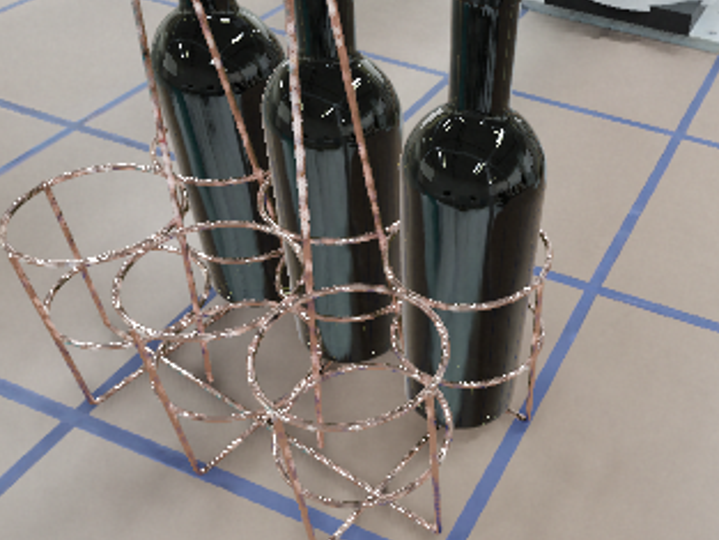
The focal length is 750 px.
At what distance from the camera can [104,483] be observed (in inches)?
17.56

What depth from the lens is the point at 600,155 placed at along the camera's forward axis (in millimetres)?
648

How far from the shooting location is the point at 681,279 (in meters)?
0.516

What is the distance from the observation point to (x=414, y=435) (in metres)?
0.441

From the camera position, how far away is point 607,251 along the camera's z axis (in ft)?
1.796

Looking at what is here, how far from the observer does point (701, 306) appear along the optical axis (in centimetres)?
49.2

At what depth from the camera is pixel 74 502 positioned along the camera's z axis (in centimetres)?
44.0

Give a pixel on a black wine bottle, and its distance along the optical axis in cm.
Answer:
(453, 242), 34.8 cm

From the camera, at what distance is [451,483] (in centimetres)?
41.2
